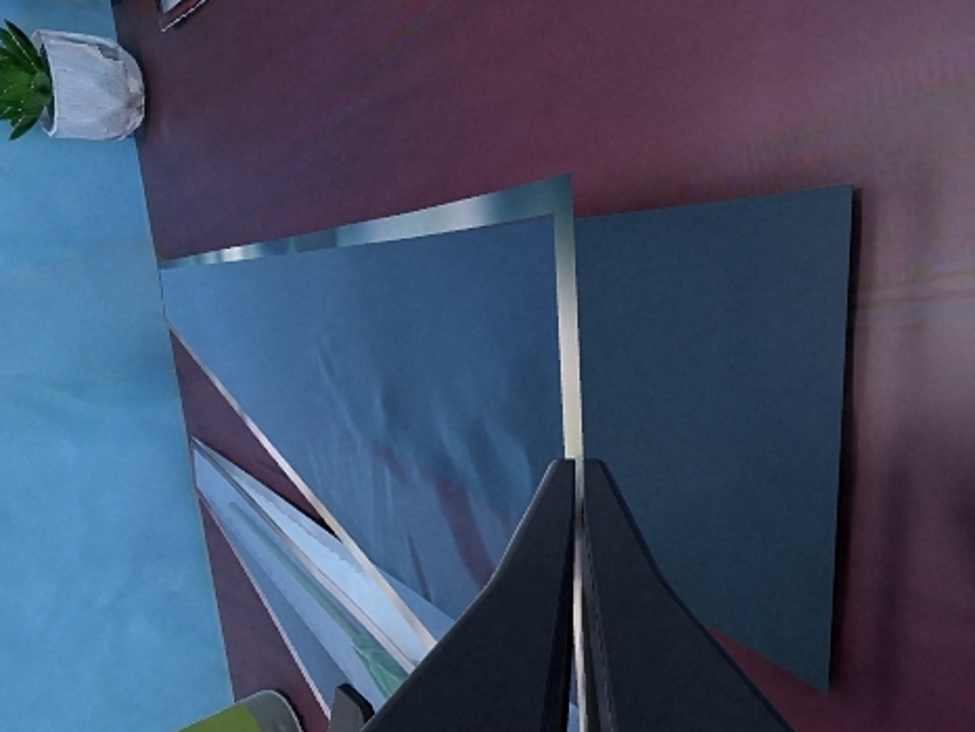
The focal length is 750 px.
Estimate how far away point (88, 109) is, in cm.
42.4
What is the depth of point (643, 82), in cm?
18.9
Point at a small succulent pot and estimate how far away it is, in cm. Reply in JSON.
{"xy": [88, 72], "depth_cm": 41.8}
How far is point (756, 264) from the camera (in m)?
0.167
